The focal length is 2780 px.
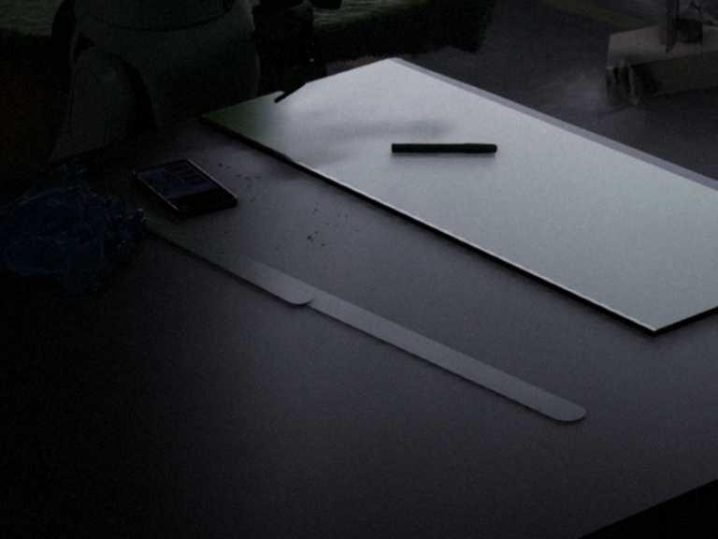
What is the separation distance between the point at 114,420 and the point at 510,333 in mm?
438

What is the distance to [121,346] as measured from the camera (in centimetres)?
300.7

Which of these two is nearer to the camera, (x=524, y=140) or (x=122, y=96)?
(x=524, y=140)

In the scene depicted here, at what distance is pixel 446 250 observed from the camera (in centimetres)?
318.4

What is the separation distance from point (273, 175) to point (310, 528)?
0.91 metres

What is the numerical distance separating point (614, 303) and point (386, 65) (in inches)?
33.89

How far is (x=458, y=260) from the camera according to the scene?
3.15 m

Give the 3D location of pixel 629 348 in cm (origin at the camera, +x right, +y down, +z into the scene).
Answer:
(28.3, 8.3, 290.9)

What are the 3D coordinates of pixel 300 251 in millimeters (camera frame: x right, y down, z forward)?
(-68, -21, 3213)

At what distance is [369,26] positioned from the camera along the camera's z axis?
413.2cm

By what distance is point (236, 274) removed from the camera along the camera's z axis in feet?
10.34

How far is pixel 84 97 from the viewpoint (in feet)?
12.48

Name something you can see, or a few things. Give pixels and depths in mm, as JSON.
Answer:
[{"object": "blue cloth", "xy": [51, 238], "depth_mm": 3234}, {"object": "marker", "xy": [402, 149], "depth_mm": 3448}, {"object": "black phone", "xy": [188, 182], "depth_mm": 3409}, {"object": "long ruler", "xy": [366, 326], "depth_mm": 3003}]

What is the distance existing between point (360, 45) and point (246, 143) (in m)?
0.63

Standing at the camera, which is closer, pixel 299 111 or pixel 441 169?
pixel 441 169

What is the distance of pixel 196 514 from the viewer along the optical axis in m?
2.64

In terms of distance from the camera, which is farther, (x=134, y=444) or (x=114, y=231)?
(x=114, y=231)

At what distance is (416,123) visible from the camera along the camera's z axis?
11.628ft
